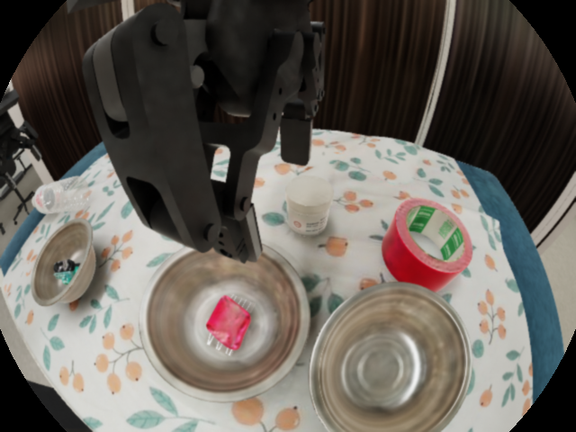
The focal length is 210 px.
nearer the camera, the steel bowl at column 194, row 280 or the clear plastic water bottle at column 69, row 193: The steel bowl.
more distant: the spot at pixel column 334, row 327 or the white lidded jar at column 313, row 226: The white lidded jar at column 313, row 226.
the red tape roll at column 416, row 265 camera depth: 16.9cm.
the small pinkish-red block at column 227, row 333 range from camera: 15.5cm.
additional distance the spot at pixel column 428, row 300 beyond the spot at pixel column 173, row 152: 10.4cm.
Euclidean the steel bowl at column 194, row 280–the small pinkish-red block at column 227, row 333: 5.9cm.
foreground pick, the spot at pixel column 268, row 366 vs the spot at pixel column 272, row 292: The spot at pixel column 268, row 366.
